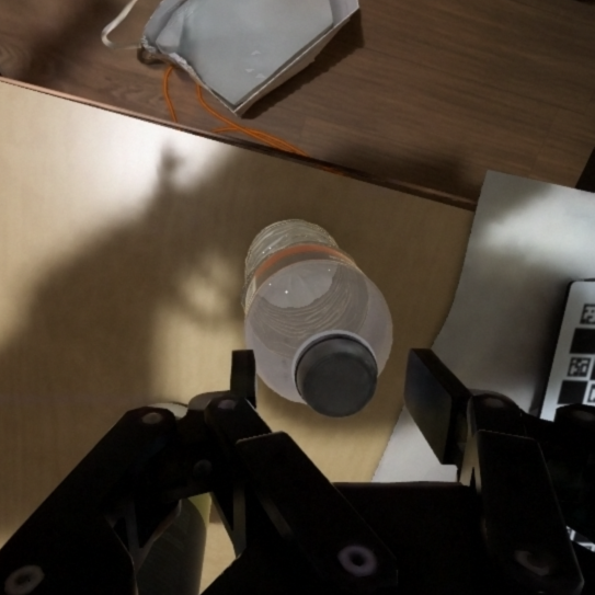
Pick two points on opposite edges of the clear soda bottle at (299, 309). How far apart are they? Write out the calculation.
Real size ≈ 5.8 cm
Edge pixels: (244, 330), (373, 282)
Size in the image = √((373 − 244)² + (330 − 282)²) = 138 px
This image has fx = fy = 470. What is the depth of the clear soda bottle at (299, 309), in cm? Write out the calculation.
Distance from the camera = focal length × real size ÷ size in the image = 470 × 5.8 ÷ 138 = 19.8 cm
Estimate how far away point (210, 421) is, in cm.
11.4
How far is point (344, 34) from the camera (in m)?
0.96
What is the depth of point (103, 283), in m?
0.36
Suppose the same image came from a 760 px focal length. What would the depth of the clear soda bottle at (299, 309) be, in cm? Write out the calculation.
Distance from the camera = focal length × real size ÷ size in the image = 760 × 5.8 ÷ 138 = 31.9 cm
